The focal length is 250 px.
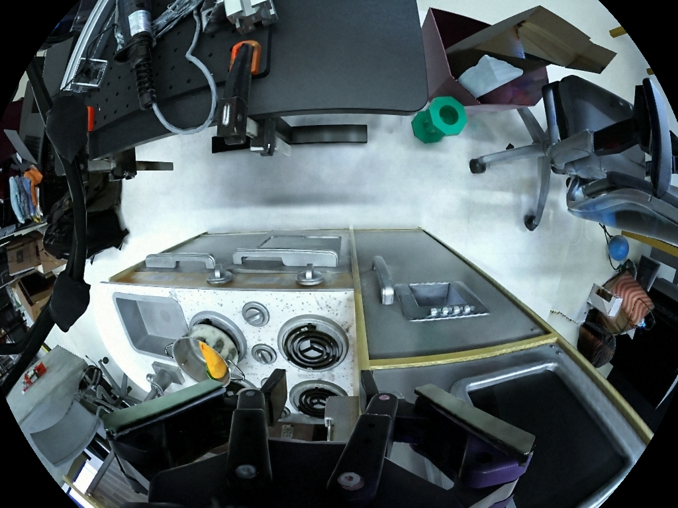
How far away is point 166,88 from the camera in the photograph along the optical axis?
0.187m

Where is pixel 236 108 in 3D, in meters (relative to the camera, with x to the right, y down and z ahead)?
(-0.084, -0.120, 0.170)

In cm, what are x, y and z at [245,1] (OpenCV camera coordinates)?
(-8.8, -23.7, 13.7)

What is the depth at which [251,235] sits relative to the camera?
2.907 feet

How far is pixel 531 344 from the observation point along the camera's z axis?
23.2 cm

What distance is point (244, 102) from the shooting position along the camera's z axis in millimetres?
182

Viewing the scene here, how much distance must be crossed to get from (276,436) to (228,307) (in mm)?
356

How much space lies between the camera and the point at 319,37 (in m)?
0.183

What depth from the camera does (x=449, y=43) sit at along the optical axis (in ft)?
2.155

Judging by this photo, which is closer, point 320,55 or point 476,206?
point 320,55

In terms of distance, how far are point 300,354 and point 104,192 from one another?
1.188 metres

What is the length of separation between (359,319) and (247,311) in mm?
215

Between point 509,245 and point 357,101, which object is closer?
point 357,101

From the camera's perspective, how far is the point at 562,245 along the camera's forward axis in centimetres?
94.1

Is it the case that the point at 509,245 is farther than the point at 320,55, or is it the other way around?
the point at 509,245

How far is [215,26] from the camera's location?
0.158 meters

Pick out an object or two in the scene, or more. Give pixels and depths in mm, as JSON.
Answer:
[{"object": "packing carton", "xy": [517, 45], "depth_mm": 282}, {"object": "grey cable", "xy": [166, 124], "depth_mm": 183}, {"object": "green cylinder", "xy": [444, 111], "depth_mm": 670}]

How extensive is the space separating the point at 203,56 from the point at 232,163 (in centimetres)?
78.2
